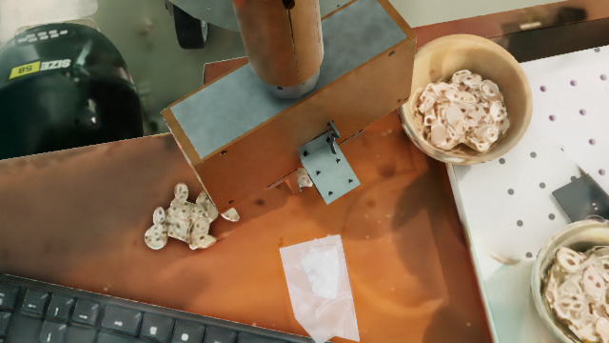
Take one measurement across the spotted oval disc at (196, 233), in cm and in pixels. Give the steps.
Physical size ≈ 2.8 cm
Opposite edges: (190, 248), (206, 215)
Apparent size = √((206 − 190)² + (248 − 215)²) = 37 px
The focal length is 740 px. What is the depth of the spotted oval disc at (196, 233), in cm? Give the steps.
Depth = focal length × physical size ÷ apparent size = 740 × 2.8 ÷ 37 = 56.0 cm
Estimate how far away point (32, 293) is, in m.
0.553
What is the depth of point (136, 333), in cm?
54.8
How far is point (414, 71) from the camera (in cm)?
57.5
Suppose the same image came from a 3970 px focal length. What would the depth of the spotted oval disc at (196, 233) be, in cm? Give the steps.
Depth = focal length × physical size ÷ apparent size = 3970 × 2.8 ÷ 37 = 300.4 cm
